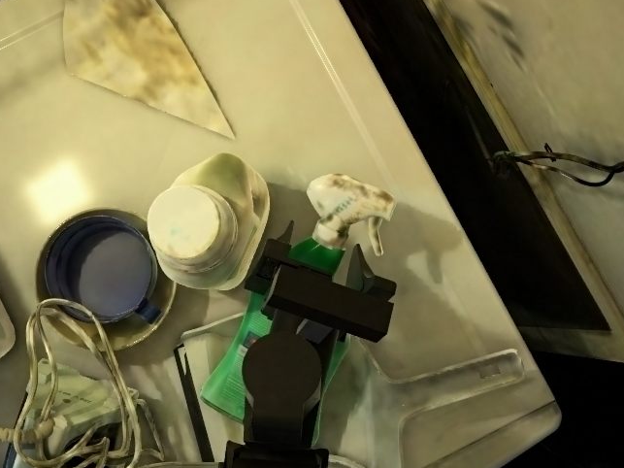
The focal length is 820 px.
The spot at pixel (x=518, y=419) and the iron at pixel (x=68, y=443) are 44 cm apart.
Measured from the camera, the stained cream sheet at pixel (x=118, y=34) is 88 cm away.
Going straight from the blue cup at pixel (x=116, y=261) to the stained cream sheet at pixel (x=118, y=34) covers 25 cm.
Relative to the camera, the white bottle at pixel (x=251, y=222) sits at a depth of 73 cm.
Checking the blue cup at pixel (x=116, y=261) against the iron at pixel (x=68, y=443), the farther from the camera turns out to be the blue cup.
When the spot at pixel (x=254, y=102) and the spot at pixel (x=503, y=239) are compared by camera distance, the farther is the spot at pixel (x=503, y=239).
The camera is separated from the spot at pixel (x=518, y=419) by 84 cm.
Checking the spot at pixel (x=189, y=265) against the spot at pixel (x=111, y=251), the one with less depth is the spot at pixel (x=189, y=265).
